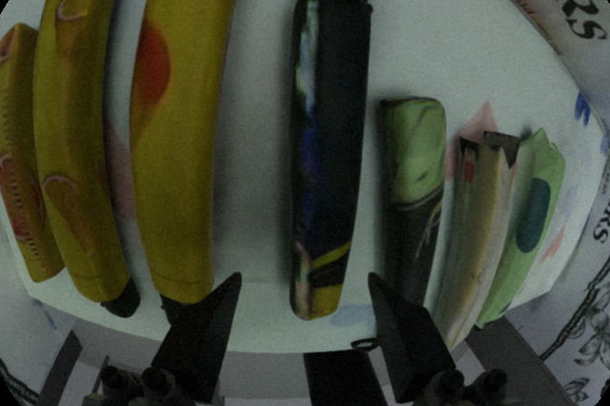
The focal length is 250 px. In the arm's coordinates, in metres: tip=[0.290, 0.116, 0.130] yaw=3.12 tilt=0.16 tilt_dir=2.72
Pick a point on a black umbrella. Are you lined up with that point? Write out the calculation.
Black umbrella: pixel (407, 248)
Where the gripper would land: (296, 239)
Offset right in the picture ≈ 0.073 m
Offset up in the picture ≈ -0.015 m
Picture right, in the arm's axes = (cos(yaw), sin(yaw)) = (cos(3.12), sin(3.12)) = (-1.000, 0.022)
Picture up, in the arm's axes = (-sin(yaw), cos(yaw)) = (-0.022, -1.000)
Move = offset right × picture right + offset up × picture up = 0.073 × (-1.000, 0.022) + (-0.015) × (-0.022, -1.000) = (-0.073, 0.017) m
New position = tip + move = (0.290, 0.116) + (-0.073, 0.017) = (0.217, 0.133) m
Distance to move = √((-0.073)² + 0.017²) = 0.075 m
Lined up (within 0.02 m)? 0.075 ≥ 0.02, so no
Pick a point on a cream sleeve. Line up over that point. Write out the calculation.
Cream sleeve: pixel (486, 168)
Where the gripper would land: (296, 239)
Offset right in the picture ≈ 0.135 m
Offset up in the picture ≈ 0.039 m
Picture right, in the arm's axes = (cos(yaw), sin(yaw)) = (cos(3.12), sin(3.12)) = (-1.000, 0.022)
Picture up, in the arm's axes = (-sin(yaw), cos(yaw)) = (-0.022, -1.000)
Move = offset right × picture right + offset up × picture up = 0.135 × (-1.000, 0.022) + 0.039 × (-0.022, -1.000) = (-0.136, -0.036) m
New position = tip + move = (0.290, 0.116) + (-0.136, -0.036) = (0.154, 0.080) m
Distance to move = √((-0.136)² + (-0.036)²) = 0.141 m
Lined up to begin with (within 0.02 m)? 0.141 ≥ 0.02, so no
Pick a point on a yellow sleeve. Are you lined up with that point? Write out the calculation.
Yellow sleeve: pixel (202, 33)
Where the gripper would land: (296, 239)
Offset right in the picture ≈ -0.040 m
Offset up in the picture ≈ 0.108 m
Picture right, in the arm's axes = (cos(yaw), sin(yaw)) = (cos(3.12), sin(3.12)) = (-1.000, 0.022)
Picture up, in the arm's axes = (-sin(yaw), cos(yaw)) = (-0.022, -1.000)
Move = offset right × picture right + offset up × picture up = -0.040 × (-1.000, 0.022) + 0.108 × (-0.022, -1.000) = (0.038, -0.109) m
New position = tip + move = (0.290, 0.116) + (0.038, -0.109) = (0.328, 0.007) m
Distance to move = √(0.038² + (-0.109)²) = 0.115 m
Lined up (within 0.02 m)? 0.115 ≥ 0.02, so no
